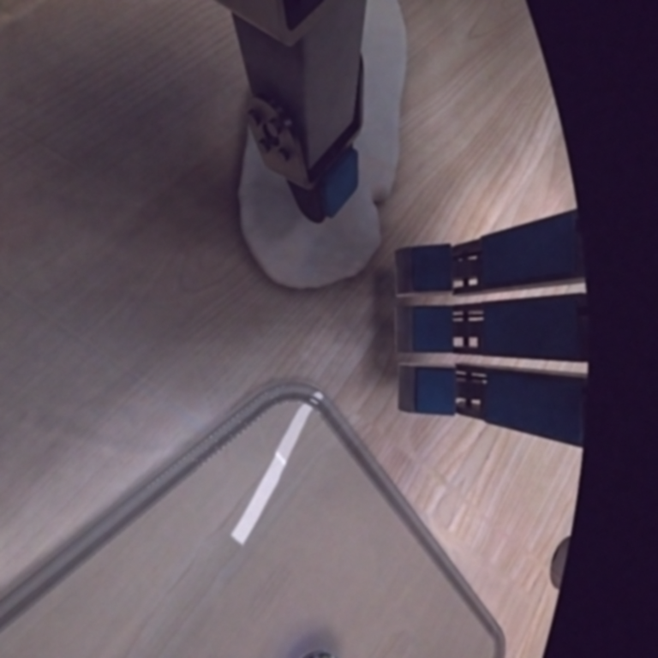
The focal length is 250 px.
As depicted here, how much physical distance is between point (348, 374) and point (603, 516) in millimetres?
138

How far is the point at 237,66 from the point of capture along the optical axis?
0.124 metres

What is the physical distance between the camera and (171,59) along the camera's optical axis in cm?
11.4

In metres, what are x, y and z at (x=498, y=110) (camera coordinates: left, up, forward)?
(-0.130, 0.168, 0.189)

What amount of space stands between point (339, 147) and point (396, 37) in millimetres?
122

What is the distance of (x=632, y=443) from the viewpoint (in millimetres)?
16

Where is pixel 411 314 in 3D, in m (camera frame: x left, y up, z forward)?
(-0.042, 0.008, 0.126)

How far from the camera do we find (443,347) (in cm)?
12.1

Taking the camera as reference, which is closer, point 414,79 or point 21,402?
point 21,402

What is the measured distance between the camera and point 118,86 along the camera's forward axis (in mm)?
108

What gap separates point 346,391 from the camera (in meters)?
0.150

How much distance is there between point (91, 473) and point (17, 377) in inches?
1.94

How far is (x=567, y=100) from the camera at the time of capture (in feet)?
0.038

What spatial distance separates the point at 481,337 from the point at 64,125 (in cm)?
20.4

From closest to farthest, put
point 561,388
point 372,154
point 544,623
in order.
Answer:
point 561,388 → point 372,154 → point 544,623

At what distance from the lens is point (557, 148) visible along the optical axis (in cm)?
21.6

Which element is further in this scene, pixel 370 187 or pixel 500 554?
pixel 500 554

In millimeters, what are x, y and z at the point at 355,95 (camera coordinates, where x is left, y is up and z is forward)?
(-9, 78, 83)

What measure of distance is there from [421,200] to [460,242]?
0.140ft

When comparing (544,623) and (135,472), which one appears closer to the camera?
(135,472)

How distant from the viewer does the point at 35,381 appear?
101mm

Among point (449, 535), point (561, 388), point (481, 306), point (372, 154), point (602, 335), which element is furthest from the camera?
point (449, 535)

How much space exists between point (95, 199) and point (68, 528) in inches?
5.57
